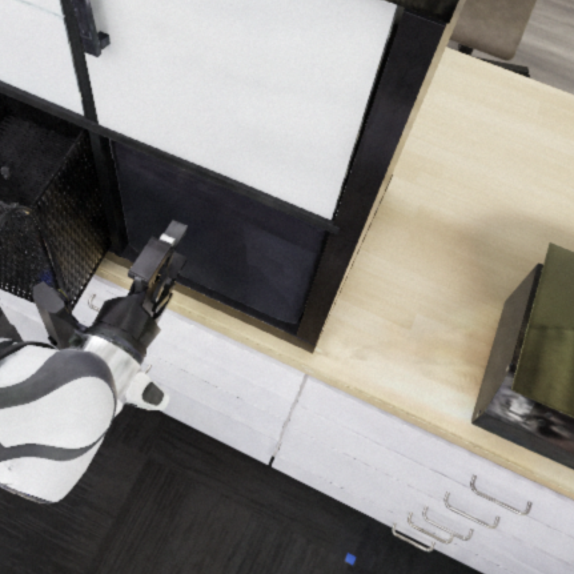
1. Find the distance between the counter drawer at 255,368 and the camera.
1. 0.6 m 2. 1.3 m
2.
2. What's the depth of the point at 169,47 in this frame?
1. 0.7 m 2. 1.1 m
1.
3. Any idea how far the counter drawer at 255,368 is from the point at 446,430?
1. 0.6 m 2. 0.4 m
2.
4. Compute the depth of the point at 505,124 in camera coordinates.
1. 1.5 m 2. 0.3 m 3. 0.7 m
1.
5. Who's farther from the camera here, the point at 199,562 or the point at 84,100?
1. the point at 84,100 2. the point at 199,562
2.
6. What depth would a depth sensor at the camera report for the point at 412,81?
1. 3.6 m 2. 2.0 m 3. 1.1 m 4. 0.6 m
4.
